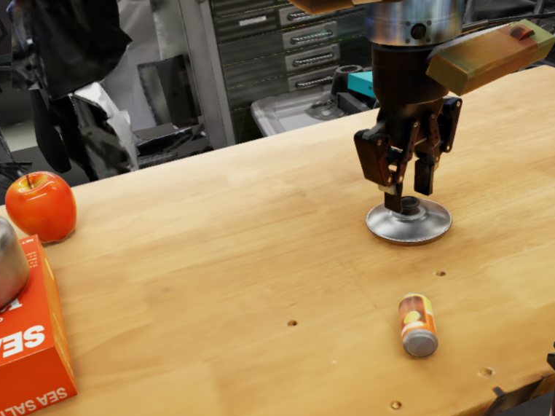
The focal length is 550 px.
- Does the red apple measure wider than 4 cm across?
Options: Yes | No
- Yes
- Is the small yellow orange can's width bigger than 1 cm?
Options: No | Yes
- Yes
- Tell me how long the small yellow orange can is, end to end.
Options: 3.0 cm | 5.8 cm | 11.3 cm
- 5.8 cm
